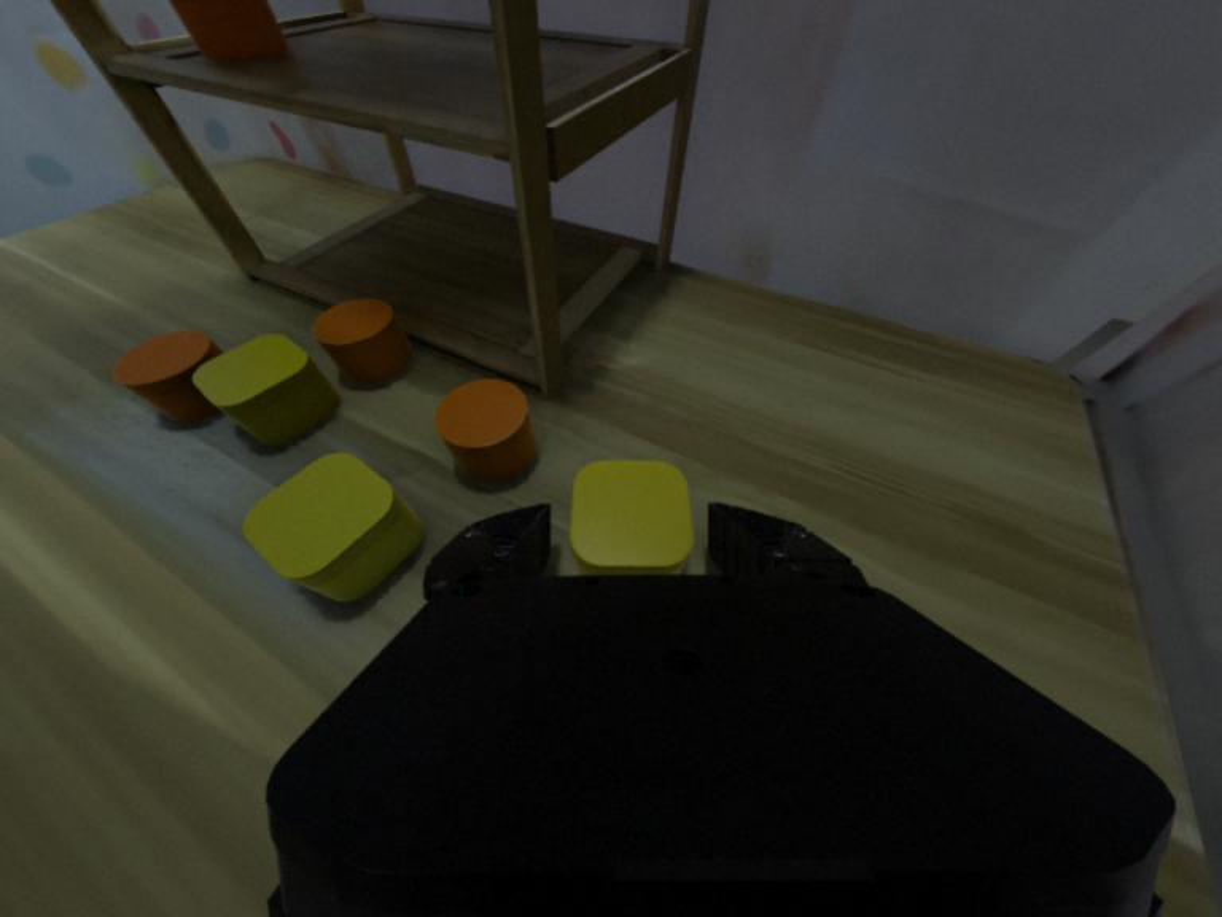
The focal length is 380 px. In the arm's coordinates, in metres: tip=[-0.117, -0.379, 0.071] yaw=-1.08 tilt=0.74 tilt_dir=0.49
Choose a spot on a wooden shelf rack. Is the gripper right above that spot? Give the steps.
Wooden shelf rack: at (393, 72)
Going straight down, the gripper lands at: (627, 534)
Offset right in the image ≈ -0.140 m
Offset up in the image ≈ 0.241 m
Image right, in the arm's axes = (cos(yaw), sin(yaw)) = (cos(-1.08), sin(-1.08)) = (0.471, -0.882)
Image up, in the arm's axes = (-sin(yaw), cos(yaw)) = (0.882, 0.471)
Move = offset right * image right + offset up * image up = -0.140 * (0.471, -0.882) + 0.241 * (0.882, 0.471) = (0.147, 0.237) m
Goal = tip + move = (-0.117, -0.379) + (0.147, 0.237) = (0.030, -0.142) m
Distance to move = sqrt(0.147^2 + 0.237^2) = 0.279 m
Lined up (within 0.02 m)? 0.279 >= 0.02, so no
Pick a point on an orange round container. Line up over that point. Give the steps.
Orange round container: at (255, 29)
Going straight down, the gripper lands at: (627, 534)
Offset right in the image ≈ -0.231 m
Offset up in the image ≈ 0.274 m
Image right, in the arm's axes = (cos(yaw), sin(yaw)) = (cos(-1.08), sin(-1.08)) = (0.471, -0.882)
Image up, in the arm's axes = (-sin(yaw), cos(yaw)) = (0.882, 0.471)
Move = offset right * image right + offset up * image up = -0.231 * (0.471, -0.882) + 0.274 * (0.882, 0.471) = (0.133, 0.333) m
Goal = tip + move = (-0.117, -0.379) + (0.133, 0.333) = (0.016, -0.046) m
Distance to move = sqrt(0.133^2 + 0.333^2) = 0.359 m
Lined up before moving (within 0.02 m)? 0.359 >= 0.02, so no
